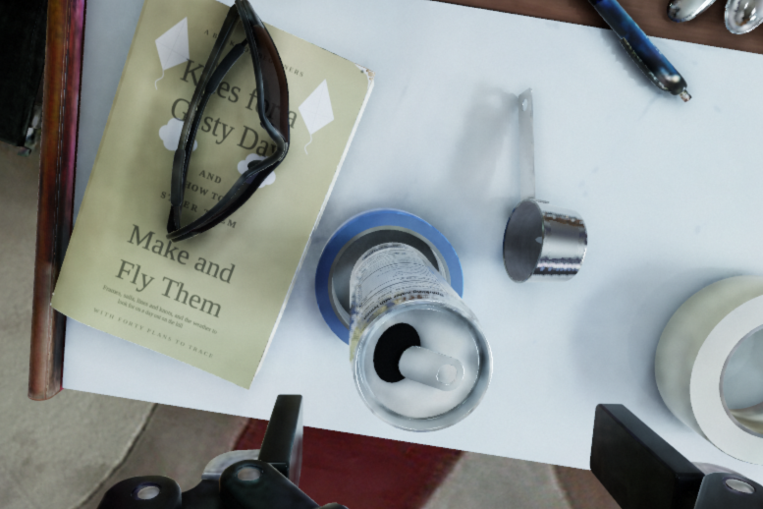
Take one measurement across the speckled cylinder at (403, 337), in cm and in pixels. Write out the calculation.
True size ≈ 5.3 cm
Endpoints: (349, 337), (486, 337)
Size in the image = 486 - 349 = 137 px
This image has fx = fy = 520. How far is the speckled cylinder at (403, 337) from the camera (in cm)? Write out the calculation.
Distance from the camera = focal length × true size / size in the image = 520 × 5.3 / 137 = 20.1 cm
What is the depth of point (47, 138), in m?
0.324
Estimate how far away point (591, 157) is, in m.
0.334
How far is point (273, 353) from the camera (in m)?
0.362
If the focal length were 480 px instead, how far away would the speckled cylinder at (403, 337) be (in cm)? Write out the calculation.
Distance from the camera = focal length × true size / size in the image = 480 × 5.3 / 137 = 18.6 cm
